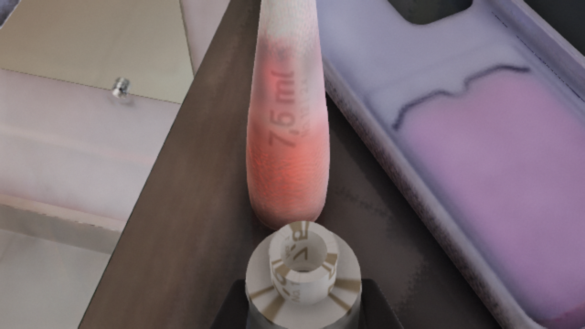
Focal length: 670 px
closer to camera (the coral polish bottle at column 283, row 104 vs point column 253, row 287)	point column 253, row 287
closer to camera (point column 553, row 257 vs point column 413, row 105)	point column 553, row 257
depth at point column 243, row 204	19.7 centimeters
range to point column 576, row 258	18.5 centimeters
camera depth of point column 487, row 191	19.7 centimeters
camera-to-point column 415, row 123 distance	21.2 centimeters
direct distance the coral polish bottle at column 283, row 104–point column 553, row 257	9.1 centimeters
